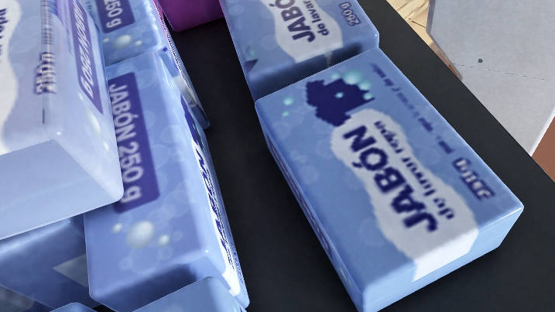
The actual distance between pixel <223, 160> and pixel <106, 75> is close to 72 mm.
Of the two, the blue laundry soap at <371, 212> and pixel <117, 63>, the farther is pixel <117, 63>.
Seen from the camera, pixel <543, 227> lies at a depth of 175 mm.
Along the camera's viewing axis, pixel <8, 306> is 164 mm out.
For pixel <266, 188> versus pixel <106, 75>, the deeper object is pixel <266, 188>.
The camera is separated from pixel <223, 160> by 221 mm.
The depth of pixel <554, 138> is 1918 mm.
